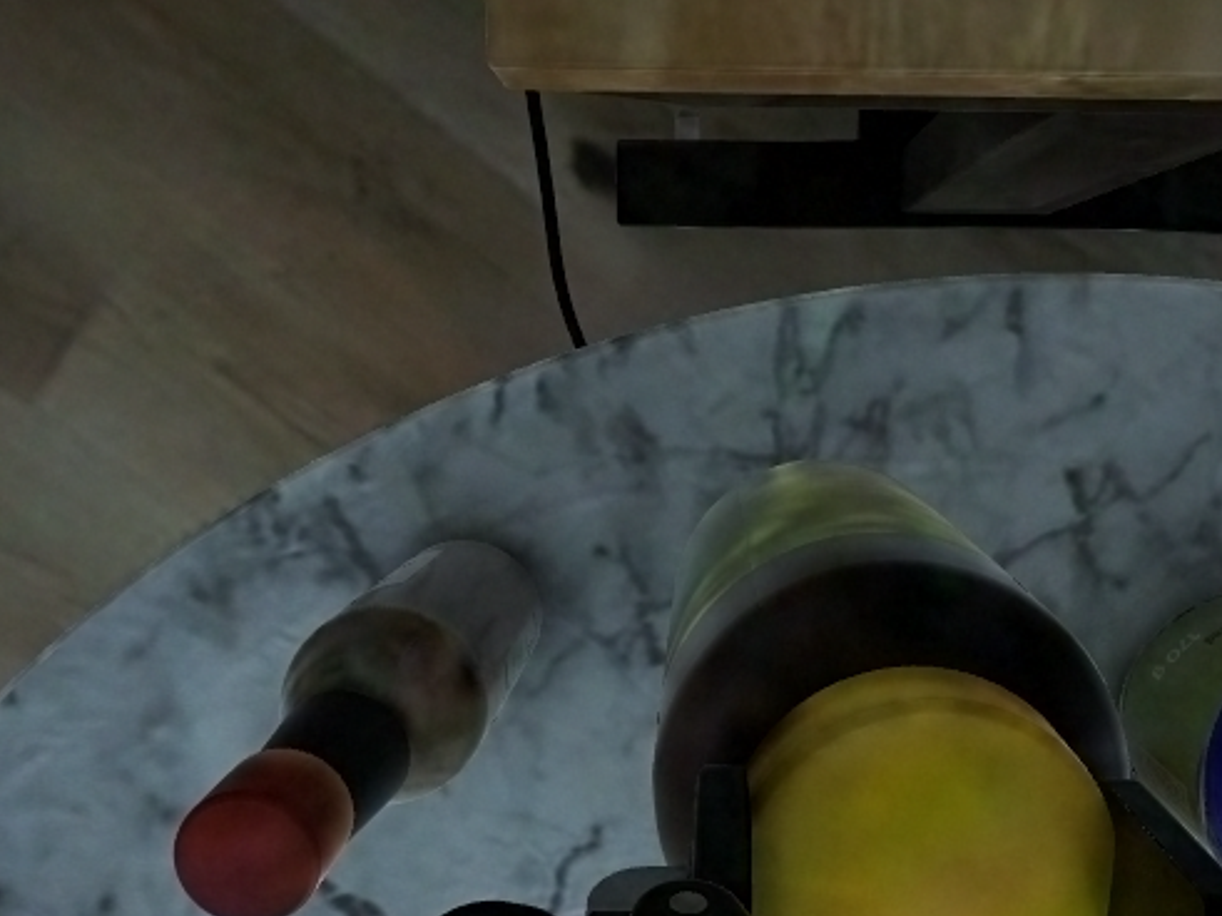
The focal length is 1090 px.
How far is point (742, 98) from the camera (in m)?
0.419
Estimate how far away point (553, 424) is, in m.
0.347
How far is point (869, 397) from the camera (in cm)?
34.9
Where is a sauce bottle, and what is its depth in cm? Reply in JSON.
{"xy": [391, 710], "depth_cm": 23.3}
